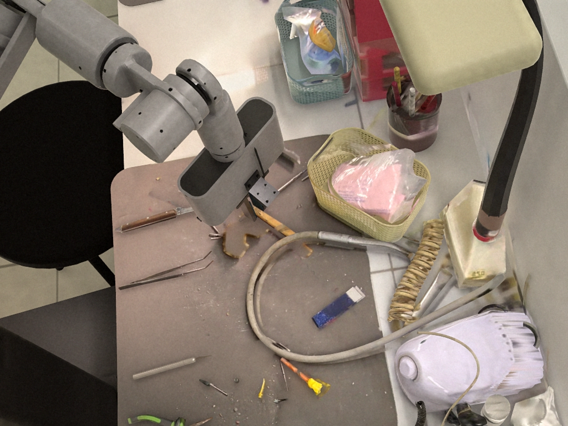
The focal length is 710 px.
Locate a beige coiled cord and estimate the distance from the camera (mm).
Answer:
(432, 234), 1003 mm

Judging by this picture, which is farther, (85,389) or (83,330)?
(83,330)

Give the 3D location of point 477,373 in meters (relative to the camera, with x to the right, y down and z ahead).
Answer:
(0.232, 0.192, 0.856)

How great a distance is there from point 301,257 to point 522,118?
17.09 inches

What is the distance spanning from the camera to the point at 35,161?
151.5 centimetres

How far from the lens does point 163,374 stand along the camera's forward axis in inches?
39.49

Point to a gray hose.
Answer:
(498, 277)

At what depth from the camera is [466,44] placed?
1.567ft

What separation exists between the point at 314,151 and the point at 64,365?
0.570 metres

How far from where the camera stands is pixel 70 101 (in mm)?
1567

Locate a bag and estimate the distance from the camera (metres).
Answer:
[300,28], 1.177 metres

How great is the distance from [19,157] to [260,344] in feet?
2.644

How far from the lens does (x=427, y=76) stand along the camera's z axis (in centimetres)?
47.6

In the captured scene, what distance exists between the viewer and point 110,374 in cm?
148.3

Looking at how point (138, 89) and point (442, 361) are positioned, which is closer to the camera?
point (138, 89)

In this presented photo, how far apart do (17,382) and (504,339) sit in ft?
2.255

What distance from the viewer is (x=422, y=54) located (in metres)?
0.480

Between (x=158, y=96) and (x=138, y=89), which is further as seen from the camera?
(x=138, y=89)

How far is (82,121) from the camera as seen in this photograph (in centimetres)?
154.0

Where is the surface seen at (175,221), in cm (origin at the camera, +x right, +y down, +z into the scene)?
(-16.7, 1.3, 110.0)
